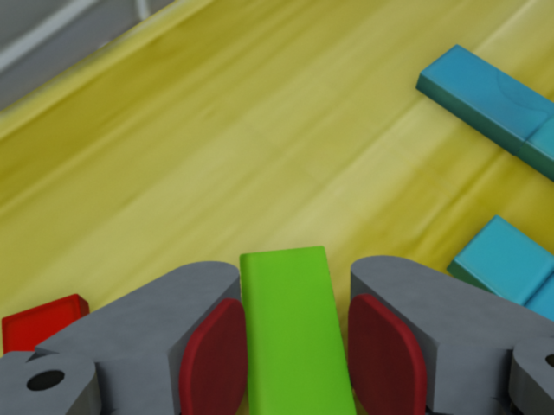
The distance between the lens and the light blue block at 489,112 is 21.1 cm.
The surface at 218,403 lies at a distance from the light blue block at 489,112 of about 17.5 cm.
In the real scene, the surface at 205,410 and the surface at 547,253 are separated by 14.2 cm, point to point.
Of the surface at 205,410 and the surface at 437,65, the one nearer the lens is the surface at 205,410.
In this image, the depth of the surface at 535,305 is roughly 16.7 cm.
The estimated depth of the surface at 528,392 from the camera is 7.7 cm.
The actual distance between the surface at 228,384 and the surface at 437,65 is close to 18.3 cm.
